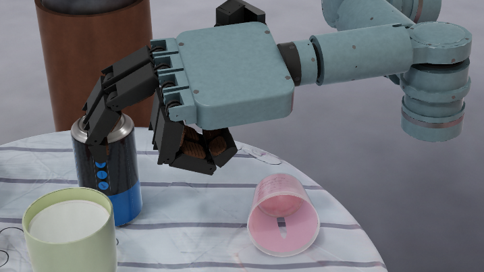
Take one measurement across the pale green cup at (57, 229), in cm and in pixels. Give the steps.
Actual span: about 8.1 cm
Edges: (23, 229), (115, 229)
Span in pixels = 115 - 23 = 92 px
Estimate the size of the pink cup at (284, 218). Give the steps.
Actual span: about 8.5 cm
Edges: (276, 256), (294, 176)
Span in pixels = sqrt((294 - 276)^2 + (256 - 176)^2) = 82 px
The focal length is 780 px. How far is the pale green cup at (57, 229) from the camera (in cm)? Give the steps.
Depth = focal length * actual span / span in pixels = 780 * 8.1 / 92 = 68.7 cm
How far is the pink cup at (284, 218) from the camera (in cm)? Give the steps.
Depth = focal length * actual span / span in pixels = 780 * 8.5 / 82 = 80.9 cm
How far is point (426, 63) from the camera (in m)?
0.745
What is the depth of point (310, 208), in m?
0.833
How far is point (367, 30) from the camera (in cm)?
73.0
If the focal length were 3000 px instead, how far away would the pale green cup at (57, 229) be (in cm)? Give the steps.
Depth = focal length * actual span / span in pixels = 3000 * 8.1 / 92 = 264.1 cm
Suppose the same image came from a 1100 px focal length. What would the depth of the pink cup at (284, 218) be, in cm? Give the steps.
Depth = focal length * actual span / span in pixels = 1100 * 8.5 / 82 = 114.0 cm
